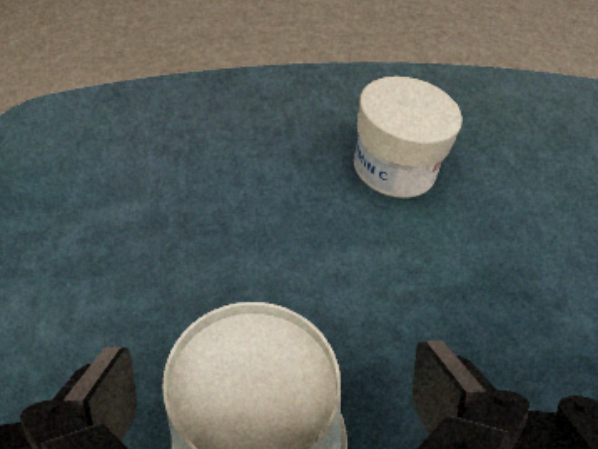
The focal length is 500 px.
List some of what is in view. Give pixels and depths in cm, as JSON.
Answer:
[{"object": "white container", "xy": [378, 172], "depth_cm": 26.8}]

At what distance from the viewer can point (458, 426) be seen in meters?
0.080

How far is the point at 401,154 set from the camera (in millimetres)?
247

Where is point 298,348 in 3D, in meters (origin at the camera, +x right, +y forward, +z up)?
(0.000, 0.156, -0.039)

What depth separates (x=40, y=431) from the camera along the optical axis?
0.279 ft

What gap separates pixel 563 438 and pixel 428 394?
0.045 metres

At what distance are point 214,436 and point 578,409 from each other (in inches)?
3.96

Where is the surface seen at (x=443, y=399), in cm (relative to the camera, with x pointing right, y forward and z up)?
(3.7, 11.7, -4.3)

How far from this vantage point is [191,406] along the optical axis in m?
0.142

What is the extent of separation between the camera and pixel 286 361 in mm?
153

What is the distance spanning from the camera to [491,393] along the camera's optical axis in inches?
4.05

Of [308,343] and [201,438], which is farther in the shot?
[308,343]

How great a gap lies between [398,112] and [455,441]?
200mm

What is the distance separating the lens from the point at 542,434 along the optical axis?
92mm

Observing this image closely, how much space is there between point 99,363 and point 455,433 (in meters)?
0.092

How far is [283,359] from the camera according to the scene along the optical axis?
0.503ft
